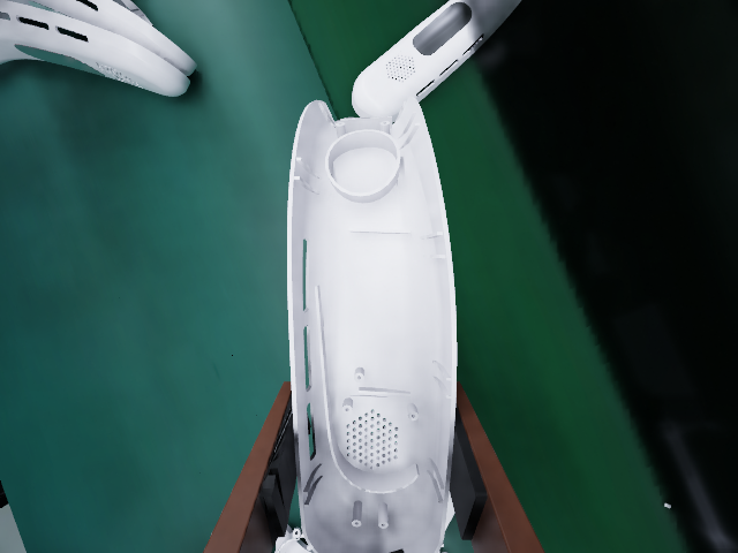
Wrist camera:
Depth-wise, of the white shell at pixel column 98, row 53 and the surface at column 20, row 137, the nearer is the white shell at pixel column 98, row 53.
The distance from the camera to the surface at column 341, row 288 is 0.10m.
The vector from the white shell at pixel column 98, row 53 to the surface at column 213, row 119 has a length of 0.07m.
